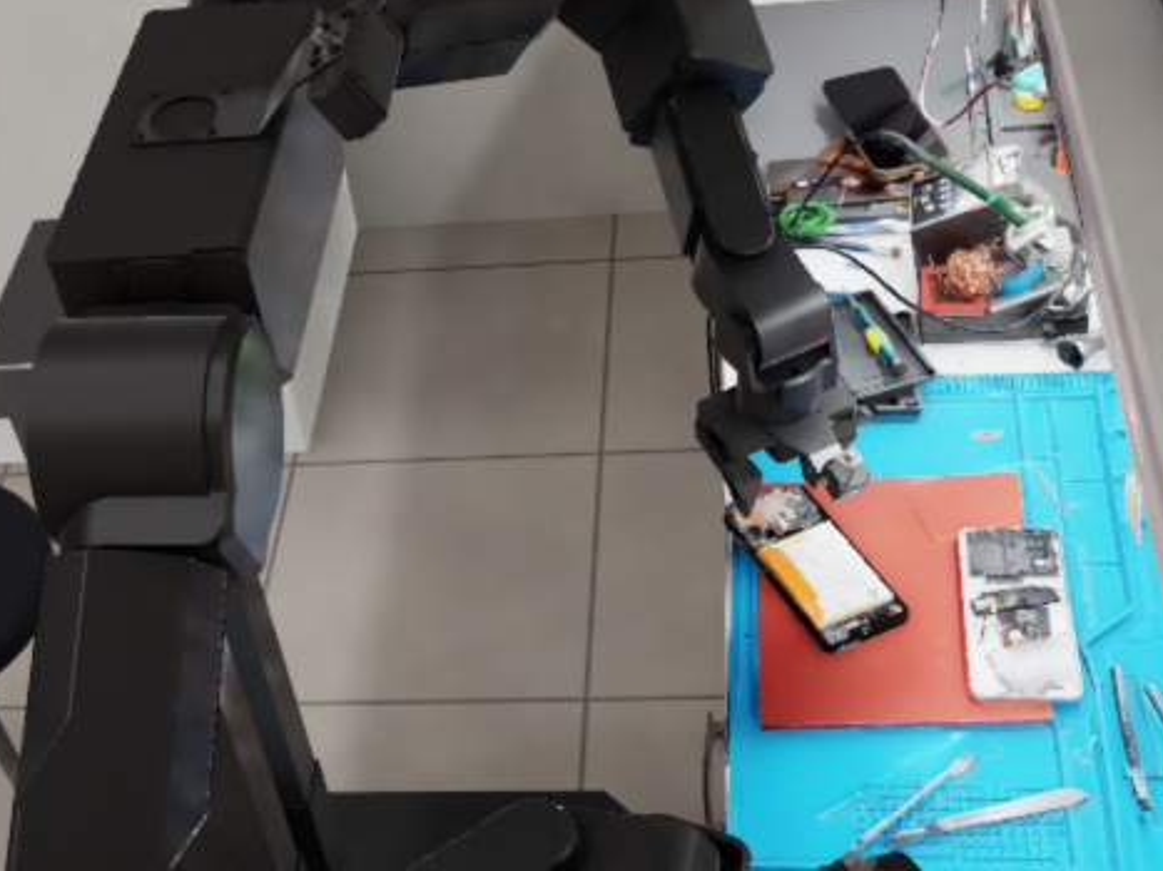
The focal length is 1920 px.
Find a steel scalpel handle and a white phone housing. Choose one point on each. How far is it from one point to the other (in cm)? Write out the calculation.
Steel scalpel handle: pixel (972, 819), depth ≈ 128.3 cm
White phone housing: pixel (1007, 680), depth ≈ 135.6 cm
Gap in the image plane ≈ 9.5 cm
Depth gap = 135.6 - 128.3 = 7.3 cm
Straight-line distance = √(gap in the image plane² + depth gap²) = √(9.5² + 7.3²) = 12.0 cm
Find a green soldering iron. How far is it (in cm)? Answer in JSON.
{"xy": [994, 200], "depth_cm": 157.2}
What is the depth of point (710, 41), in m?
1.41
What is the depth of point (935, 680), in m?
1.37
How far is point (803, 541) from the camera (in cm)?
147.3
